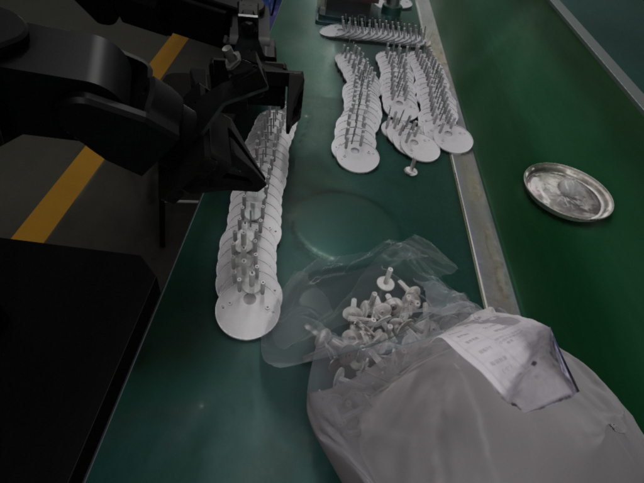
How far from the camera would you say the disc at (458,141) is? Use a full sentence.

The image puts the disc at (458,141) at a depth of 720 millimetres.

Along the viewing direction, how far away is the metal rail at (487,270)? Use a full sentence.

The metal rail at (487,270) lies at roughly 538 millimetres from the camera.

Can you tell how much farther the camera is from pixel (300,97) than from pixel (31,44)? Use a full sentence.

The range offset of pixel (300,97) beyond pixel (31,44) is 297 millimetres.

